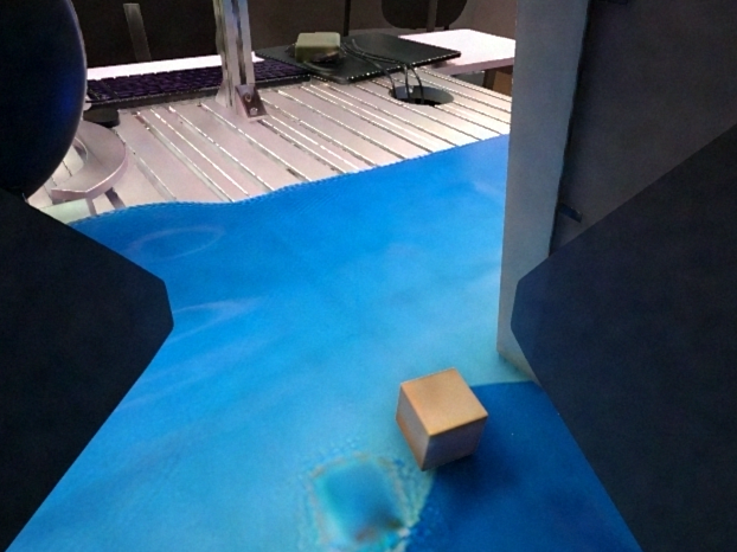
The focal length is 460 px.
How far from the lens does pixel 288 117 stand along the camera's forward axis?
24.03 inches

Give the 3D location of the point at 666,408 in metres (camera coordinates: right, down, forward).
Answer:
(0.033, 0.015, 0.051)

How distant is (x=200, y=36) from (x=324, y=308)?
4.230ft

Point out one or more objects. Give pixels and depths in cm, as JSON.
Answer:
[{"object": "small wooden cube", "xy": [433, 422], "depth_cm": 19.9}, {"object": "olive-green block", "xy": [313, 45], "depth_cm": 75.3}]

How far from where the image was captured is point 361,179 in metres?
0.455

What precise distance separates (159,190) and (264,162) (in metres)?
0.106

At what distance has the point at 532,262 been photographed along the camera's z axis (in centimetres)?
20.2

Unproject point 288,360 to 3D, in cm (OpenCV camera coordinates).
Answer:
(-4.5, 4.8, 26.0)

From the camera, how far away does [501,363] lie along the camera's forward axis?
10.69 inches

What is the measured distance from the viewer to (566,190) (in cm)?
16.6

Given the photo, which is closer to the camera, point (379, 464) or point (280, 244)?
point (379, 464)

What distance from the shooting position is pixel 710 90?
11.2cm

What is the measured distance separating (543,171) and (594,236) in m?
0.113

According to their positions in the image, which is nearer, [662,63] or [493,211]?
[662,63]

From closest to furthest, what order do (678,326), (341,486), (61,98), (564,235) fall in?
(678,326) → (564,235) → (341,486) → (61,98)

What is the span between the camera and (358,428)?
0.740 feet

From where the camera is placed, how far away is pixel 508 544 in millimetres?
192

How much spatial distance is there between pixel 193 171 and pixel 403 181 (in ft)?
0.716
